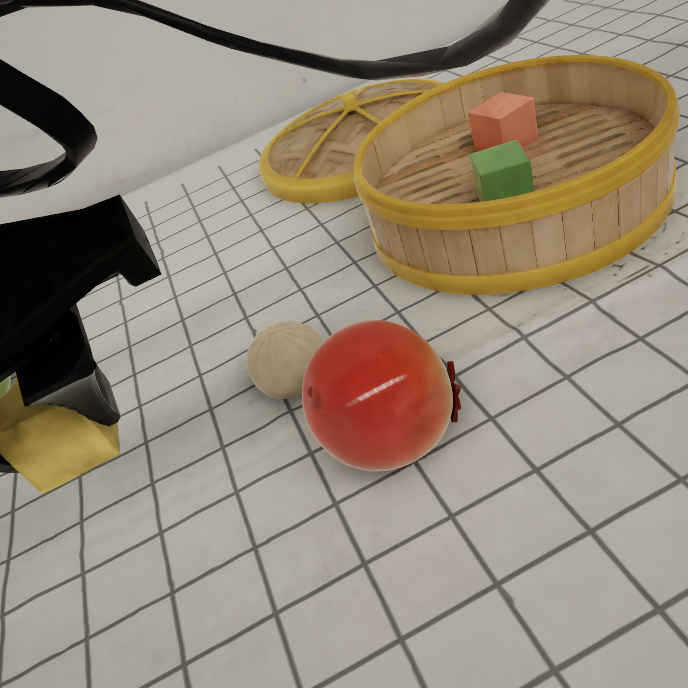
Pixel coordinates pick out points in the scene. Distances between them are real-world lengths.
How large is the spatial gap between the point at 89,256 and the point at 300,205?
42.3 centimetres

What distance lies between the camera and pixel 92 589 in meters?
0.337

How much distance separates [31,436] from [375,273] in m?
0.292

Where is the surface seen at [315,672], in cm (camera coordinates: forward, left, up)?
(27.0, 1.2, -14.1)

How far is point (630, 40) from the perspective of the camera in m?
0.632

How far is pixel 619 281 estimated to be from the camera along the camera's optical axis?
0.383m

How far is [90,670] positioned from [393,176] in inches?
15.82

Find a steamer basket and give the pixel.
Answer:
[406,193]

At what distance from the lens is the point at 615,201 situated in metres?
0.375

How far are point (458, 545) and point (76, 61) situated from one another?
2.110ft

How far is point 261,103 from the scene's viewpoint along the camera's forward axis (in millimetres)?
754

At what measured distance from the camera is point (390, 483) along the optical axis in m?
0.329

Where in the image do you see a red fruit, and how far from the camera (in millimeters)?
(358,373), 294 millimeters

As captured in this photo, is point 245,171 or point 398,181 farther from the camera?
point 245,171

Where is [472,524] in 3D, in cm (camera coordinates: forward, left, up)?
(29.8, -6.1, -8.5)

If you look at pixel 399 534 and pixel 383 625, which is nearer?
pixel 383 625

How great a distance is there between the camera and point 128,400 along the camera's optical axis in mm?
451

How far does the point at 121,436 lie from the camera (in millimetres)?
424

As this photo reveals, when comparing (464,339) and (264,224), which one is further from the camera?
(264,224)
